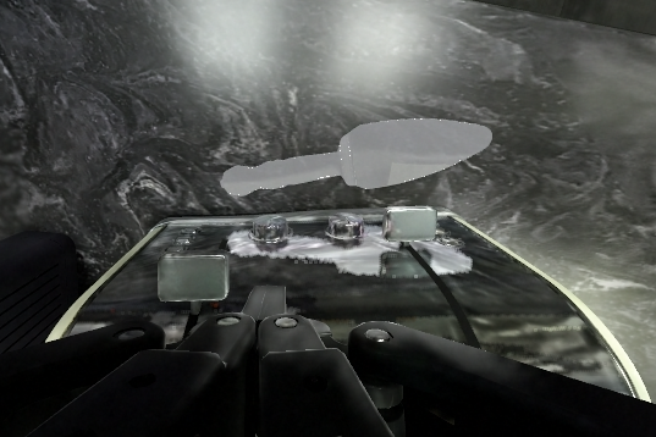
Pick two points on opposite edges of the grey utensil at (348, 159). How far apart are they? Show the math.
Actual size ≈ 23.9 cm
Endpoints: (220, 181), (492, 135)
Size in pixels = √((492 - 220)² + (181 - 135)²) = 276 px
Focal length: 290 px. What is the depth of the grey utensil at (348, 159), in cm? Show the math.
Distance = focal length × actual size / size in pixels = 290 × 23.9 / 276 = 25.1 cm
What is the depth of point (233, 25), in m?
0.236
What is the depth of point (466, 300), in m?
0.139
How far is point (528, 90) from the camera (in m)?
0.248
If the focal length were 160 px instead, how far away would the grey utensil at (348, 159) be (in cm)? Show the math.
Distance = focal length × actual size / size in pixels = 160 × 23.9 / 276 = 13.9 cm
